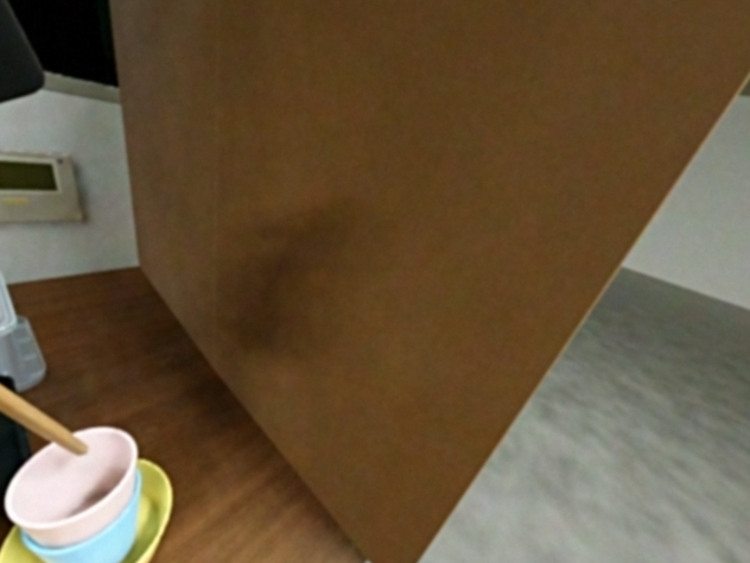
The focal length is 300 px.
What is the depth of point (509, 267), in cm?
17.4
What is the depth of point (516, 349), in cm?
18.1
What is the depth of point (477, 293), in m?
0.19
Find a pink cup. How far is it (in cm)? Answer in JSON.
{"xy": [74, 508], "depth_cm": 27.9}
